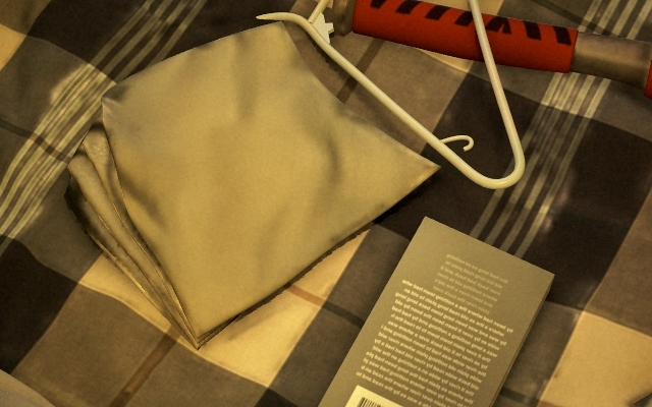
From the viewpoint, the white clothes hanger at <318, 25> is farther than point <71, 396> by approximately 178 mm.
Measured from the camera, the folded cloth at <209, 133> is 1135 mm away.
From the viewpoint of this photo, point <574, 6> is 1218 mm away.
